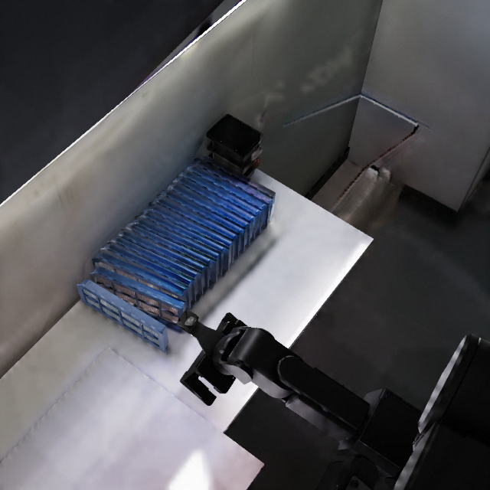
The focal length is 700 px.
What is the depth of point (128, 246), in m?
1.385
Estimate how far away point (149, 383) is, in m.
1.308
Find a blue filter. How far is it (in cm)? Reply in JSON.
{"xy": [137, 318], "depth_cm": 129.4}
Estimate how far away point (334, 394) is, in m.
1.020
